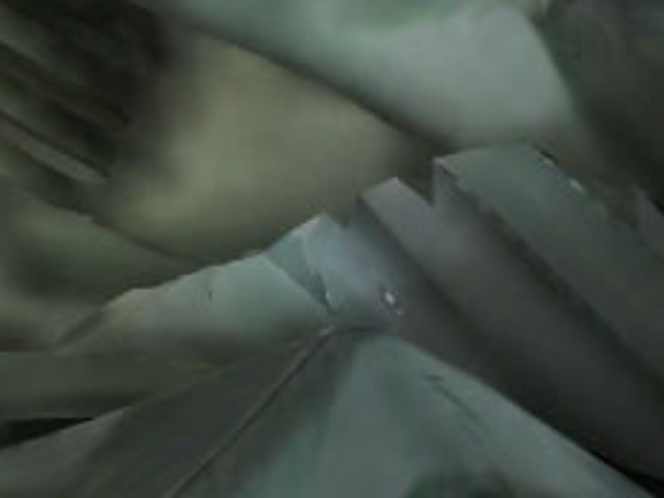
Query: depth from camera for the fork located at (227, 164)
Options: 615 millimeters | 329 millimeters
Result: 615 millimeters
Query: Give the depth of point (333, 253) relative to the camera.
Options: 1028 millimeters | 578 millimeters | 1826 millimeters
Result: 578 millimeters
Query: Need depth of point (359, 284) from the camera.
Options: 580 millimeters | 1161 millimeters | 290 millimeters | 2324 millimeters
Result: 580 millimeters
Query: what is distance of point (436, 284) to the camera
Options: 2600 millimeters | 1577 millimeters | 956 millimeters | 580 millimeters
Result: 580 millimeters
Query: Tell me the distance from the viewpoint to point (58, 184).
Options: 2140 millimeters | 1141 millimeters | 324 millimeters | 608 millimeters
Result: 608 millimeters
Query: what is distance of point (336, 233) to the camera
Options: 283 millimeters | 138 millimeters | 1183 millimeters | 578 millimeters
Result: 578 millimeters
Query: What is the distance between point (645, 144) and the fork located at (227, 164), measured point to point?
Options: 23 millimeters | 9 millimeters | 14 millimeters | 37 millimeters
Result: 37 millimeters
